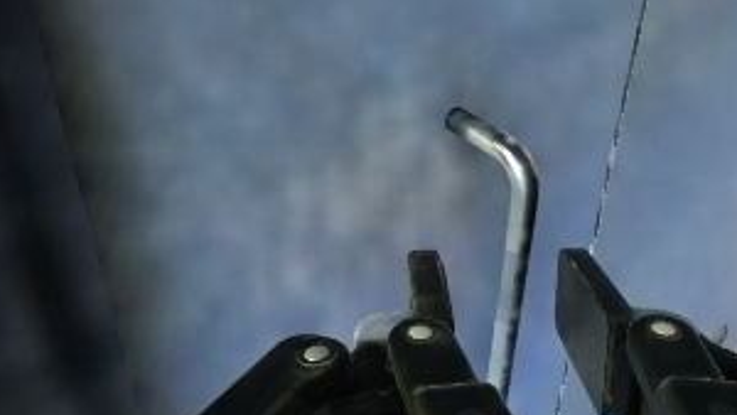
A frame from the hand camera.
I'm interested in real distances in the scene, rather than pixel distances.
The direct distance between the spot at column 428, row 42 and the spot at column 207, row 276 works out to 7.0 cm.
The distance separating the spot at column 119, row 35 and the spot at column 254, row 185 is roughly 4.3 cm.
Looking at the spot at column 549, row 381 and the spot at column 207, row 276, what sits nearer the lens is the spot at column 207, row 276.
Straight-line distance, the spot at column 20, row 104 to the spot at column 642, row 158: 22.0 cm.
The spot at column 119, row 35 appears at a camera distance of 10.6 cm.
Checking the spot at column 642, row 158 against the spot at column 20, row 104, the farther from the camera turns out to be the spot at column 642, row 158.
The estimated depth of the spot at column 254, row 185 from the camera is 14.0 cm.
